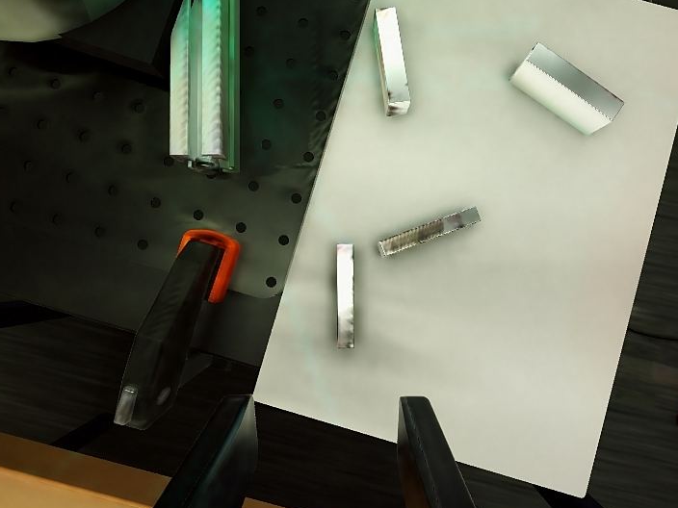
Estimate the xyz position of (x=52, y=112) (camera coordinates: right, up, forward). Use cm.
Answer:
(-16.7, 8.3, 16.5)

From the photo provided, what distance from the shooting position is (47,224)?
6.36 inches

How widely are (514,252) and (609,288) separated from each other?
59mm

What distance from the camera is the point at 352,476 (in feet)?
2.725

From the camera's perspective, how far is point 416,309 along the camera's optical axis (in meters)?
0.157

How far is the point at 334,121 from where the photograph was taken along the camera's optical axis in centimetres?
16.5

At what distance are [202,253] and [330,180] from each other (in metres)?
0.082

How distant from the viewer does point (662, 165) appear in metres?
0.157

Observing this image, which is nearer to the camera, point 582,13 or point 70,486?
point 70,486

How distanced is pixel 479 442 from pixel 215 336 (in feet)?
0.554

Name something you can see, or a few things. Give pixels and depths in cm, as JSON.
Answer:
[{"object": "short bar", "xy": [344, 318], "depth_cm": 14.5}]

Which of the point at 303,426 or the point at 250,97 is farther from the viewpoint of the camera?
the point at 303,426

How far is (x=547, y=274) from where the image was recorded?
155 millimetres

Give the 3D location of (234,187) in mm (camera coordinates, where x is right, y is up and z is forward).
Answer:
(-60, 39, 159)

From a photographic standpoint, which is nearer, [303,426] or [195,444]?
[195,444]

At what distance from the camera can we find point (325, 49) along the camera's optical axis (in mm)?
162

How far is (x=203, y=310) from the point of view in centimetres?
16.9

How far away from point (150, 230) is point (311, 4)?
0.163 meters
